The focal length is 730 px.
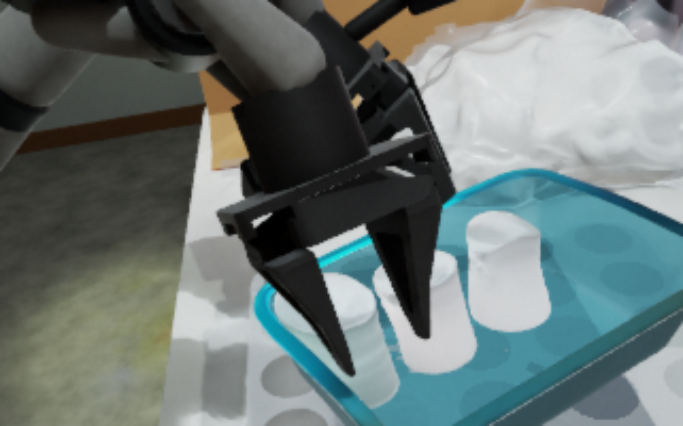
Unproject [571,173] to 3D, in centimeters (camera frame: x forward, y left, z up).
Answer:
(73.6, -22.7, 3.8)

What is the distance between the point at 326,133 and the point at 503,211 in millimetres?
314

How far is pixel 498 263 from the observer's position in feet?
1.86

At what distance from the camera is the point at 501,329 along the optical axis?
576 mm

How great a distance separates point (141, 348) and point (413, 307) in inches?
60.88

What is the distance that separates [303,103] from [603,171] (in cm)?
49.1

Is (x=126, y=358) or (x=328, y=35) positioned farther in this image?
(x=126, y=358)

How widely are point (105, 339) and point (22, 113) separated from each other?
1469mm

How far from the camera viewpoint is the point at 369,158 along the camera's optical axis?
1.114 feet

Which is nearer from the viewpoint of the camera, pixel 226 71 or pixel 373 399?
pixel 226 71

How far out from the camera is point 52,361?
1795 mm

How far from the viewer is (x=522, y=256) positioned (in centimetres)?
56.8

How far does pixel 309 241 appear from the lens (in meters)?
0.33

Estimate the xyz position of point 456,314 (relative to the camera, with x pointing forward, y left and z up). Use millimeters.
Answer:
(546, -86, -76)

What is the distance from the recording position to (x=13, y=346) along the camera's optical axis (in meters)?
1.87

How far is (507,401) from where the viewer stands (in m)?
0.40

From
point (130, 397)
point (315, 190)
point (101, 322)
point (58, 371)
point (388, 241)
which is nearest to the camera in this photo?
point (315, 190)

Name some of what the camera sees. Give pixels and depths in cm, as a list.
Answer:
- blue plastic basket (441, 422): 50.2 cm
